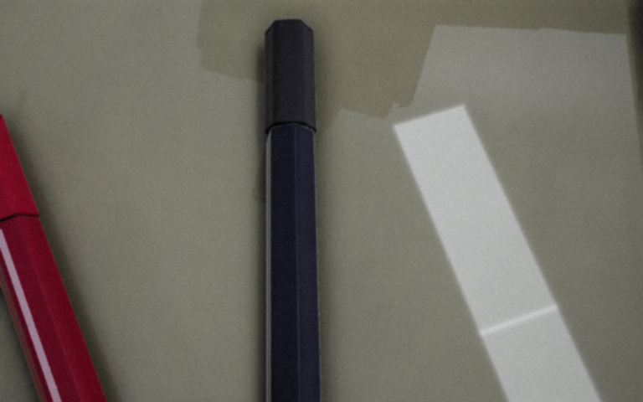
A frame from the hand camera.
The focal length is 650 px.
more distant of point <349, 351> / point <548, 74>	point <548, 74>
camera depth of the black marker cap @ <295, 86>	14.2 cm
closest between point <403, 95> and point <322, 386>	point <322, 386>
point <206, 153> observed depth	14.9 cm
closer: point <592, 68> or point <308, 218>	point <308, 218>
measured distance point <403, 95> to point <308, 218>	4.2 cm
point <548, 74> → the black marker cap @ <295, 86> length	6.3 cm
